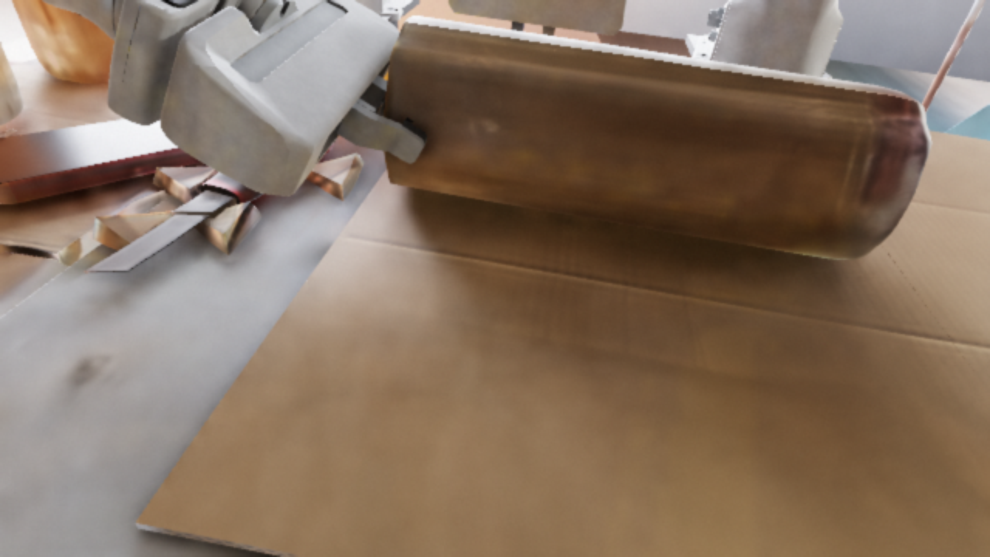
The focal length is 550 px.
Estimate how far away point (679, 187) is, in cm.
34.5
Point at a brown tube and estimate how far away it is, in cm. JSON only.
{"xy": [740, 124], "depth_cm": 32.7}
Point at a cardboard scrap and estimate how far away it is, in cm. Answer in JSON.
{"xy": [221, 228], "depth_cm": 34.5}
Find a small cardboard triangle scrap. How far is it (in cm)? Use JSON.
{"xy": [331, 172], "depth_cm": 42.0}
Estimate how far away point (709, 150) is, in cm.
33.3
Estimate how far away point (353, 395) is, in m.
0.26
